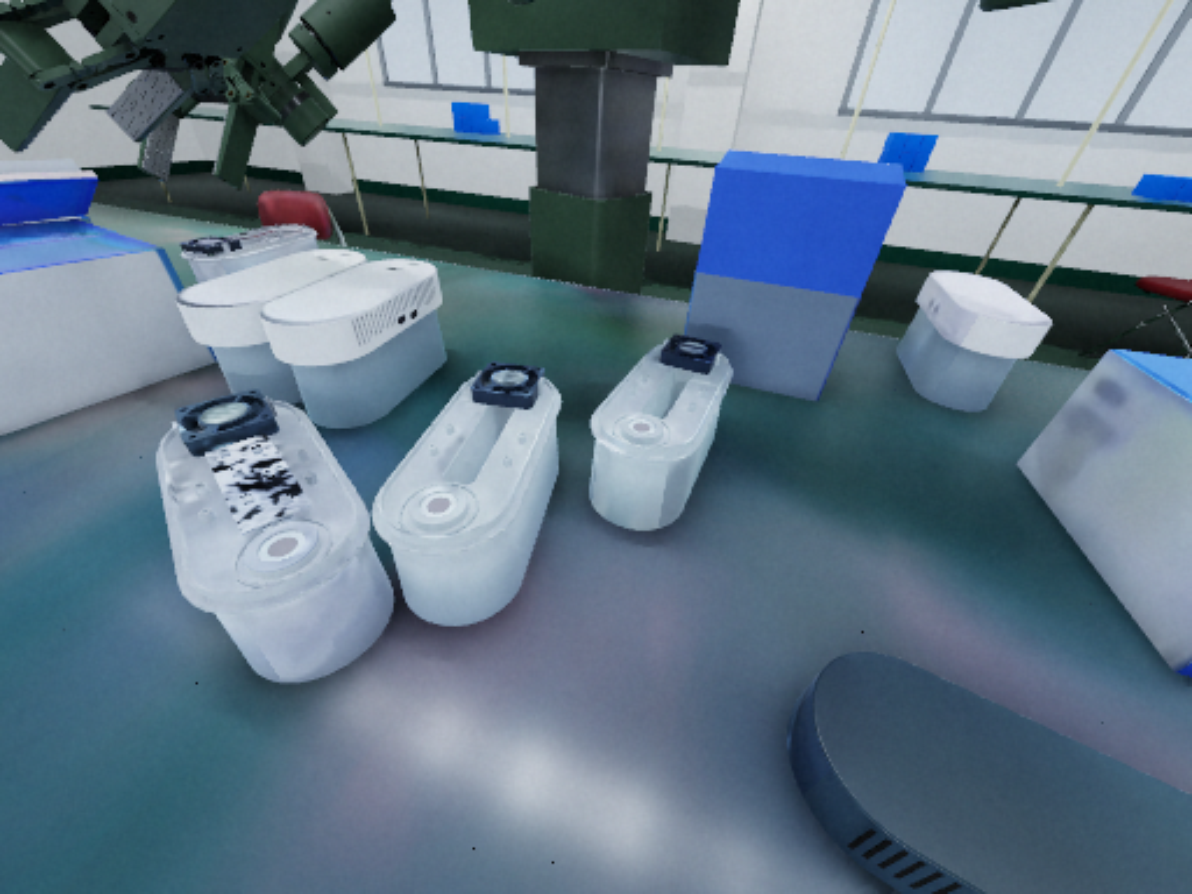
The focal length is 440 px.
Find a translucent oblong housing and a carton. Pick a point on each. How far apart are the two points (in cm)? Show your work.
Translucent oblong housing: pixel (252, 524), depth ≈ 18.1 cm
Carton: pixel (771, 329), depth ≈ 39.9 cm
Offset across the image ≈ 32.9 cm
Depth offset = 39.9 - 18.1 = 21.8 cm
Distance = √(offset across the image² + depth offset²) = √(32.9² + 21.8²) = 39.5 cm
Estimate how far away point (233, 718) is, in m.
0.185
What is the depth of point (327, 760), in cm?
17.5
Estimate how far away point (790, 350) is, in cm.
40.4
